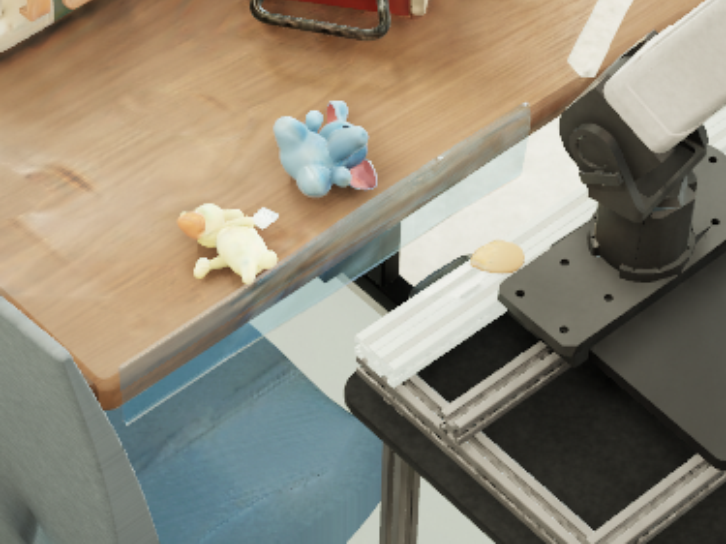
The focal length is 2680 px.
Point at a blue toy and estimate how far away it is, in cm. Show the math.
Position in the image: (304, 151)
Edge pixels: (280, 162), (367, 141)
Size in the image = sqrt((367 - 280)^2 + (162 - 141)^2) = 89 px
True size: about 6.2 cm
Distance from the camera = focal length * true size / size in the image = 2680 * 6.2 / 89 = 186.7 cm
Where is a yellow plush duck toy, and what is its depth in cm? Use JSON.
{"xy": [248, 256], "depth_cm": 173.4}
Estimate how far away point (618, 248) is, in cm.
171.4
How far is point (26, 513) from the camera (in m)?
1.775
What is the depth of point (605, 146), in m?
1.643
